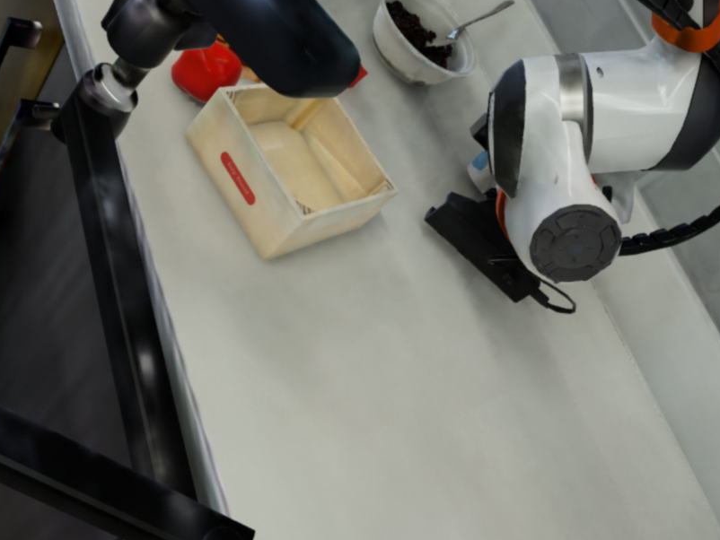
Q1. What's the distance to the white bowl at (x=420, y=74) from the camera position?
(A) 154.4 centimetres
(B) 90.1 centimetres
(C) 264.6 centimetres
(D) 453.5 centimetres
A1. B

Q2. Given 90 centimetres, is the wooden open box at (x=340, y=185) nearer the camera than that?
(A) No
(B) Yes
A2. B

Q3. Which is at less depth: the point at (x=226, y=343) or the point at (x=345, y=276)?
(A) the point at (x=345, y=276)
(B) the point at (x=226, y=343)
A3. B

Q4. How much distance separates the camera from the point at (x=344, y=518)?
(A) 115.3 centimetres
(B) 491.3 centimetres
(C) 55.9 centimetres
(D) 238.0 centimetres
A4. C

Q5. what's the real distance the wooden open box at (x=340, y=185) to the white bowl at (x=420, y=74)
(A) 6.7 centimetres
(B) 12.8 centimetres
(C) 47.5 centimetres
(D) 24.7 centimetres
A5. D

Q6. I want to know how far the point at (x=558, y=465) is from the point at (x=685, y=350).
(A) 25.7 centimetres
(B) 12.5 centimetres
A6. A

Q7. the point at (x=685, y=350) further from lens than the point at (x=179, y=328)
(A) Yes
(B) No
A7. A

Q8. How far is the point at (x=558, y=465) from me, looking through this camera?
(A) 46.3 centimetres
(B) 73.8 centimetres
A8. B

